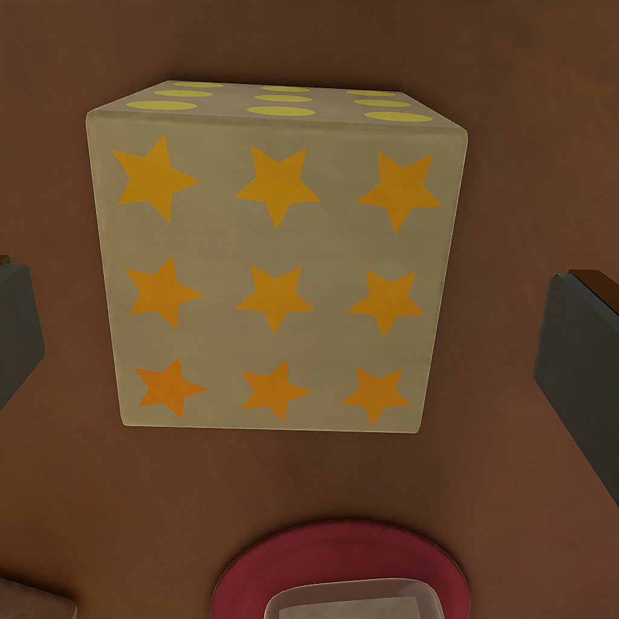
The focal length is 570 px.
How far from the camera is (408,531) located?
18.2cm

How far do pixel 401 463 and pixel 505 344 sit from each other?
0.049 metres

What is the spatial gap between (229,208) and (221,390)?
1.25 inches

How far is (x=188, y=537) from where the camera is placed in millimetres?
184

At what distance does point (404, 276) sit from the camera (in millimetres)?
87

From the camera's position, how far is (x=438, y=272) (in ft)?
0.285

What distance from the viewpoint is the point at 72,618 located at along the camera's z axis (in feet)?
0.617

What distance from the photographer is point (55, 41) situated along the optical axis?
119 mm

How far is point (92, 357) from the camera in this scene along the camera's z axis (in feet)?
0.503

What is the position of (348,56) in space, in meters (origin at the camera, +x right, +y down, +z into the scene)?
(0.008, -0.054, 0.122)

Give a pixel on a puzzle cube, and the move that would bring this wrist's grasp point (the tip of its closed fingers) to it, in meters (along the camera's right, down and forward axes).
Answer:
(329, 243), offset (0.006, -0.011, 0.005)

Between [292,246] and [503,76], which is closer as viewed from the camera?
[292,246]

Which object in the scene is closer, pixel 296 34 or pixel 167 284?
pixel 167 284

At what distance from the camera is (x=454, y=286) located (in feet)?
0.480

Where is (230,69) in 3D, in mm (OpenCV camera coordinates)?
(-17, -52, 122)

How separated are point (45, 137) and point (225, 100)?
0.187 ft

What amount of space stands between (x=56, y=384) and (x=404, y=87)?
11.9cm

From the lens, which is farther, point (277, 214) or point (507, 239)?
point (507, 239)
